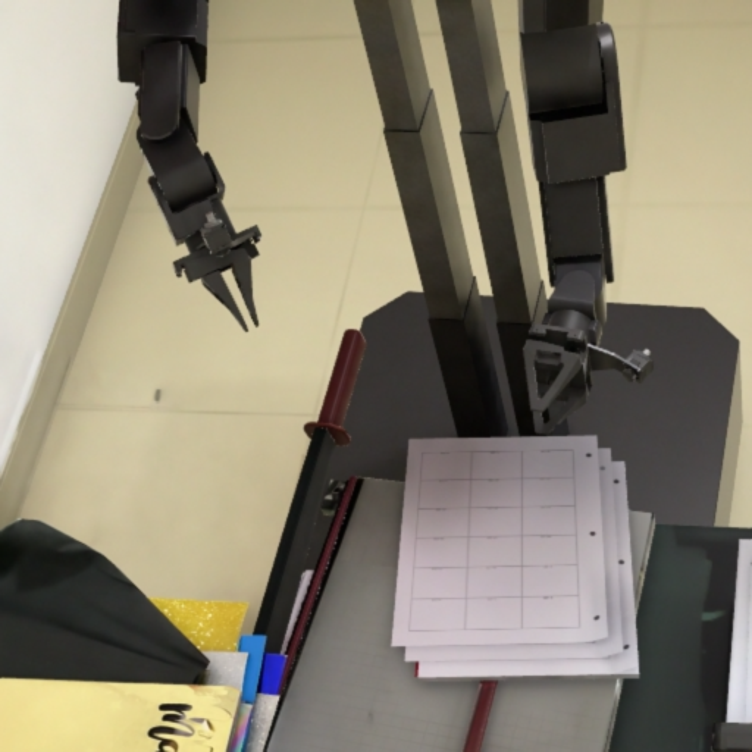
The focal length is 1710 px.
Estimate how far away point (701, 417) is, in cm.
254.6
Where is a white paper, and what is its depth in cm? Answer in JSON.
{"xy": [738, 711], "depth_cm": 165.6}
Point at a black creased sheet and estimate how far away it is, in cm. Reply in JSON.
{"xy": [46, 573], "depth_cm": 179.5}
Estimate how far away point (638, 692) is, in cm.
176.5
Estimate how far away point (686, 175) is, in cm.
320.3
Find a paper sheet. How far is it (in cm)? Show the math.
Location: (514, 551)
Edges: (399, 542), (602, 538)
Span in pixels = sqrt((602 - 399)^2 + (542 - 538)^2) = 203 px
Actual span ≈ 22.0 cm
Distance = focal length * actual span / span in pixels = 1710 * 22.0 / 203 = 185.3 cm
